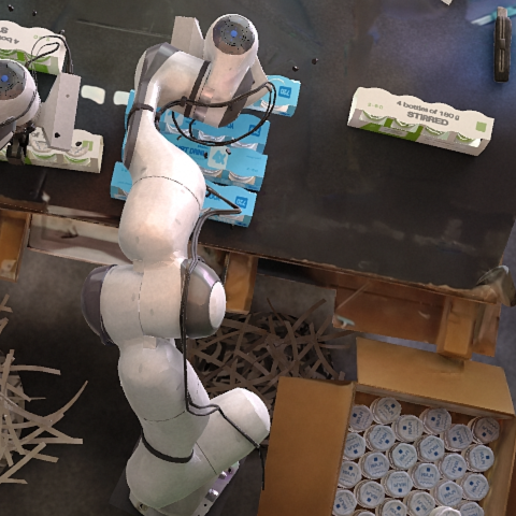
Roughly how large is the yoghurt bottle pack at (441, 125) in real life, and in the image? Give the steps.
Actual size ≈ 27.8 cm
Edge pixels: (351, 104), (491, 137)
Size in pixels = sqrt((491 - 351)^2 + (137 - 104)^2) = 144 px
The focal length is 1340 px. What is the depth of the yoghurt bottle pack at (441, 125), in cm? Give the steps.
Distance = focal length * actual size / size in pixels = 1340 * 27.8 / 144 = 258.7 cm
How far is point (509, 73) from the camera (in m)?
2.715
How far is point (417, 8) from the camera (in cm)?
273.0
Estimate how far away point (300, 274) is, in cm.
275.8
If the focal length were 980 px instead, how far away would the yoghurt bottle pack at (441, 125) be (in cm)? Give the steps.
Distance = focal length * actual size / size in pixels = 980 * 27.8 / 144 = 189.2 cm
